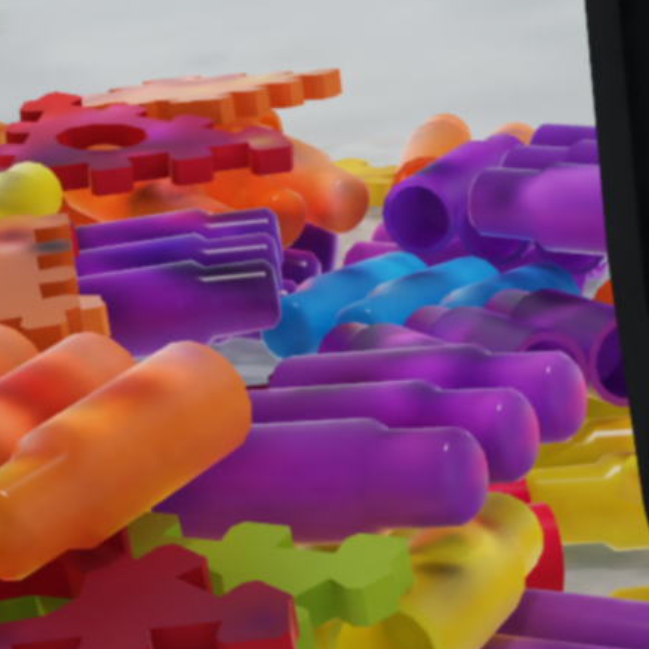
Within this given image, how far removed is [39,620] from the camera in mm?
331

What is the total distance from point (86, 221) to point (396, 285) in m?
0.097

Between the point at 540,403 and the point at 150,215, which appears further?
the point at 150,215

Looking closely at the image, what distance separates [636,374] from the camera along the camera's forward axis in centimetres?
18.7

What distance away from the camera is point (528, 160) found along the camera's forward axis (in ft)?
1.732

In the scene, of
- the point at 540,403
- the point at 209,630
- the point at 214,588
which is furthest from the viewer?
the point at 540,403

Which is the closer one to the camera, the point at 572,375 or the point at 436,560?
the point at 436,560

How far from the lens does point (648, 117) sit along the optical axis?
18.3cm

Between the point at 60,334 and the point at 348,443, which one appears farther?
the point at 60,334

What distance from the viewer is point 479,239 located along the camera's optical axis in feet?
1.843

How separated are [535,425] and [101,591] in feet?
0.220

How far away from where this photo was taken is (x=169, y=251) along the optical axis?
1.699 ft

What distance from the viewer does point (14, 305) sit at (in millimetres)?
405

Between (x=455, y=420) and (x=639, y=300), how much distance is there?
0.611 ft

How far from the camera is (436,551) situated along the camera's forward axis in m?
0.357

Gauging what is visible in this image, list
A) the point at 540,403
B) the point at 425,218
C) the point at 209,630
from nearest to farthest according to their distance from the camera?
the point at 209,630 → the point at 540,403 → the point at 425,218

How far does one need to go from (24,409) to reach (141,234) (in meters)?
0.180

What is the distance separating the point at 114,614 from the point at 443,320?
0.169 meters

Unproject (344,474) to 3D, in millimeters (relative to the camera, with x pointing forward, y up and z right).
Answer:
(359, -18, 2)

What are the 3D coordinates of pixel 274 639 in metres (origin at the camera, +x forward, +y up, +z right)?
(0.319, -0.033, -0.005)

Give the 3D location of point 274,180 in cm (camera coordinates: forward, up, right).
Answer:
(57.2, 2.7, -0.9)

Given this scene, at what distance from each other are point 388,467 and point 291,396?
0.029 meters

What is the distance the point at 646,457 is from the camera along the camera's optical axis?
18.7 centimetres
